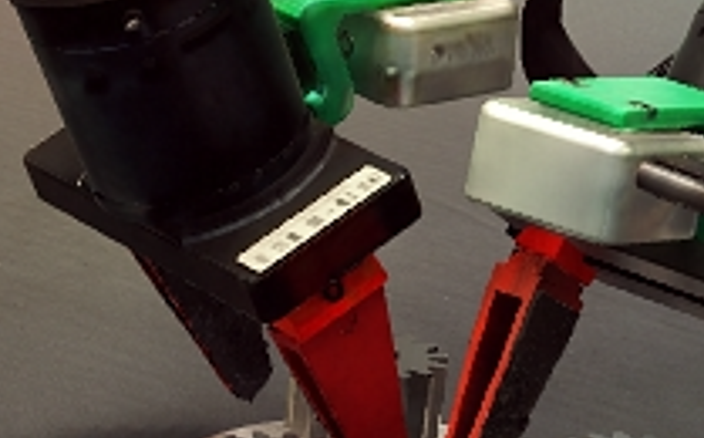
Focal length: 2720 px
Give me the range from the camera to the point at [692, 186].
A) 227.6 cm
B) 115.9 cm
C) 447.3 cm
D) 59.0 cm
D
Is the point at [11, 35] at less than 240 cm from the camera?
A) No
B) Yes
B
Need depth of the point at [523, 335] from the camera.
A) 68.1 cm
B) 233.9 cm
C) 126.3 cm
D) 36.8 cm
A
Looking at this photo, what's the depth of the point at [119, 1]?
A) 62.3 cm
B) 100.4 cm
A
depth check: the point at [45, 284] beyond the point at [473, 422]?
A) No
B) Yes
B
